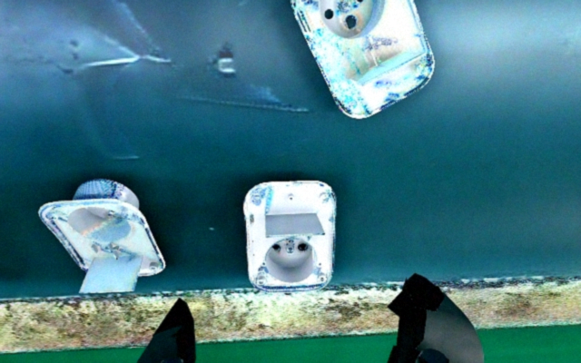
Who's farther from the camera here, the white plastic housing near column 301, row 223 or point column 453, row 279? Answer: Point column 453, row 279
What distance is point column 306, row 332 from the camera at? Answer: 27.3 centimetres
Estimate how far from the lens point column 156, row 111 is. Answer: 20.7 centimetres
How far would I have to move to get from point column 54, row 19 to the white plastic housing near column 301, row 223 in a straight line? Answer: 17.5 centimetres
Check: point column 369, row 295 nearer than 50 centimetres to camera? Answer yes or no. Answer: Yes
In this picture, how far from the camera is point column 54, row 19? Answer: 18.6 centimetres
